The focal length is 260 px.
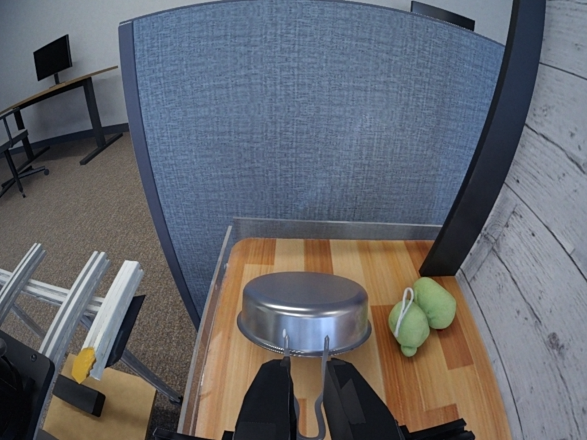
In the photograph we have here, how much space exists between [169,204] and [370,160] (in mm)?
244

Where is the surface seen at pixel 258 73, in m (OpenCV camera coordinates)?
(-0.033, -0.140, 0.223)

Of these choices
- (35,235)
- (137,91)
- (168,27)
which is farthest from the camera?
(35,235)

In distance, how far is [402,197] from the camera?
0.302 m

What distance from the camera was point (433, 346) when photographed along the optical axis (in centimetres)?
18.7

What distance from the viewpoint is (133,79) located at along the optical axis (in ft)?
0.697

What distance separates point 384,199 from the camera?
30.3cm

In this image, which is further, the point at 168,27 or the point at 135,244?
the point at 135,244

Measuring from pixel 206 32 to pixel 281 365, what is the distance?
0.267 metres

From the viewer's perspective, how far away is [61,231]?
1056 mm

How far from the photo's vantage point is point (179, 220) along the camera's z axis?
317mm

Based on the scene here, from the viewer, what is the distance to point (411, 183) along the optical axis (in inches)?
11.45

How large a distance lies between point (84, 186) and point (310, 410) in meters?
1.977

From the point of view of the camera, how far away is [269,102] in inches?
9.43

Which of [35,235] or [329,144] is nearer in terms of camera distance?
[329,144]

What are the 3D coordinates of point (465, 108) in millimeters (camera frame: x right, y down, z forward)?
(194, -126, 235)

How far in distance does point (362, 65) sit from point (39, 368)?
415 mm
